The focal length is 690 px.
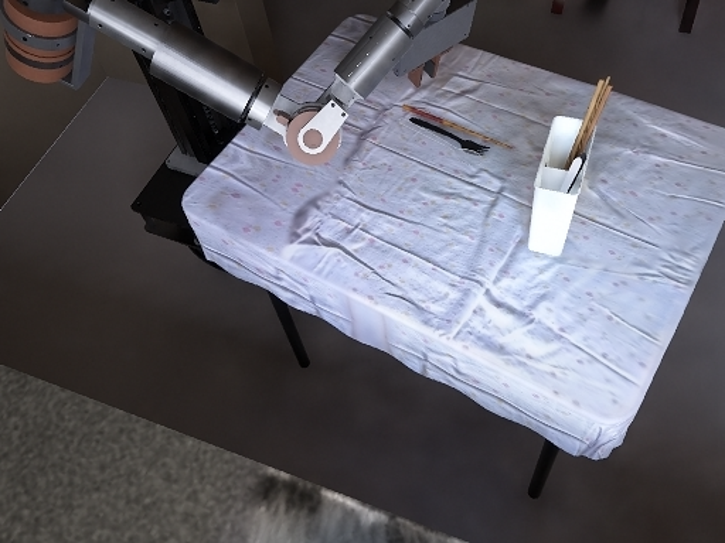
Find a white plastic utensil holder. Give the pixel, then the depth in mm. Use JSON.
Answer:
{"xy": [547, 239], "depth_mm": 1090}

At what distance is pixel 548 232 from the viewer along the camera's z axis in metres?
1.07

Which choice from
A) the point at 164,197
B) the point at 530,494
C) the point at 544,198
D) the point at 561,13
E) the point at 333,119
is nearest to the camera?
the point at 333,119

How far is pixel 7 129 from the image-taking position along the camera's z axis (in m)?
2.26

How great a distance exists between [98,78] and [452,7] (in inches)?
76.85

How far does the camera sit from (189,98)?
5.331ft

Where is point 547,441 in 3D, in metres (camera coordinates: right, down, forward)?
(0.354, 0.327, 1.313)

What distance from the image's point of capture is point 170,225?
1.82m

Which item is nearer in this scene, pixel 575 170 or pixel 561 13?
pixel 575 170

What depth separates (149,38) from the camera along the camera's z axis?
0.82 meters

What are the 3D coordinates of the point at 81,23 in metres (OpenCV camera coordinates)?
(-0.342, -0.302, 0.835)

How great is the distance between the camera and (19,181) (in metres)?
2.37

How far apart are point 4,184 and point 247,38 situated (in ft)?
3.15

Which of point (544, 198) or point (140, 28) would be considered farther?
point (544, 198)

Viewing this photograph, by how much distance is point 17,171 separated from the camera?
7.705 ft

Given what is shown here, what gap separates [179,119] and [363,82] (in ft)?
2.75

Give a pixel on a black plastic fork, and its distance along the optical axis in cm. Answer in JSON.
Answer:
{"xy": [476, 146], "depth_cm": 126.2}

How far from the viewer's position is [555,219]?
1041mm

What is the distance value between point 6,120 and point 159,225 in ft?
2.78
